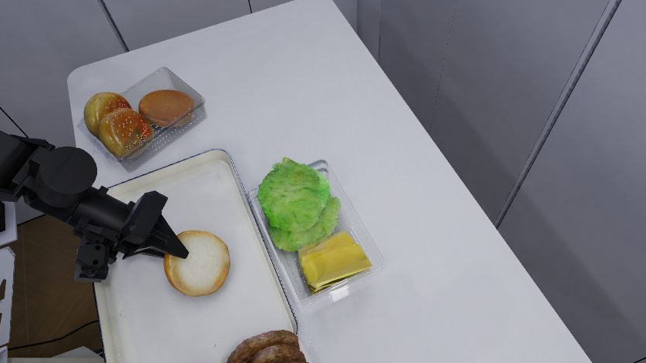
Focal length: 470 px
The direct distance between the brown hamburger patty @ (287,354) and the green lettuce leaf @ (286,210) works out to 8.7 inches.
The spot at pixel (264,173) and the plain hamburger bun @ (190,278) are 9.1 inches apart.
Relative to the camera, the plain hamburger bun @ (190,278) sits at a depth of 26.0 inches.
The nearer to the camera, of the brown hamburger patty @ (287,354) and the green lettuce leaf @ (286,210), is the brown hamburger patty.
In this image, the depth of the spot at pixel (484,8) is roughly 37.5 inches.
